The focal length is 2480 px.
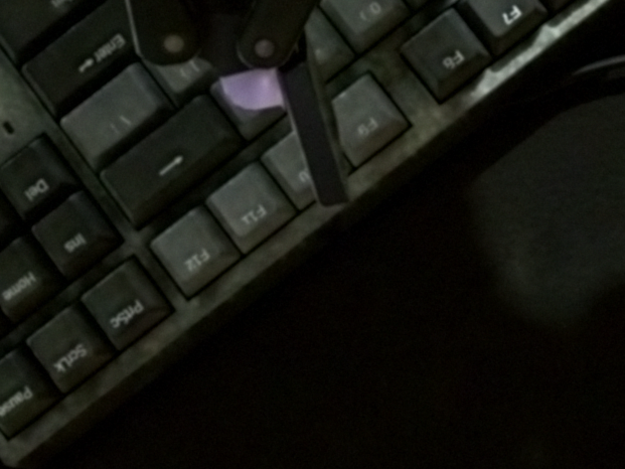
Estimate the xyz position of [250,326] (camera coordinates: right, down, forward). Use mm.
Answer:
(-17, 26, 692)

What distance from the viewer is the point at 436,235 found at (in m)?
0.686

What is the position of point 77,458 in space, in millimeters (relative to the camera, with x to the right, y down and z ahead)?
(-66, 63, 696)

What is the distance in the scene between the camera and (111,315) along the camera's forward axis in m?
0.658

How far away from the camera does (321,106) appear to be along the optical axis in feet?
1.772

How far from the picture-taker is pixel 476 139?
2.254 feet

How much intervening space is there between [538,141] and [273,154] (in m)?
0.078

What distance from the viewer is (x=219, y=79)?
0.682 metres

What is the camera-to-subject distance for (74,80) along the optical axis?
2.209 ft

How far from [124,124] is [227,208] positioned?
0.123ft

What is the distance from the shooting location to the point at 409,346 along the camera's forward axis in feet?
2.246

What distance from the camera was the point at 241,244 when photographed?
659 mm

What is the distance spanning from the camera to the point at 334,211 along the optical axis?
0.663m

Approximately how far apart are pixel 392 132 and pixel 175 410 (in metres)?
0.103

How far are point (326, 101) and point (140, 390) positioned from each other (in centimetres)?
16.4

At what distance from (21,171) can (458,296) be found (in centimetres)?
12.5

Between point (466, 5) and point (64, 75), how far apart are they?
0.111 meters

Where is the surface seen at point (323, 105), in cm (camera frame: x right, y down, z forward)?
(0.2, -2.8, 54.6)
